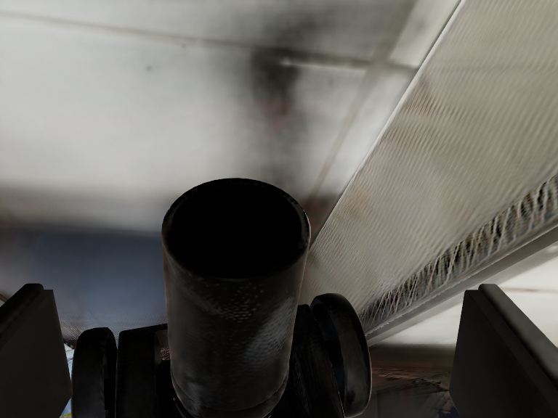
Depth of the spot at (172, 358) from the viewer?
In this image, the depth of the spot at (172, 358) is roughly 13.9 cm.
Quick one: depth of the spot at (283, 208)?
The distance from the camera to the spot at (283, 208) comes out to 12.5 cm.
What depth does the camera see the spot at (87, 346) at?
The camera is separated from the spot at (87, 346) by 18.3 cm.
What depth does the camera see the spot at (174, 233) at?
In this image, the depth of the spot at (174, 233) is roughly 11.9 cm.
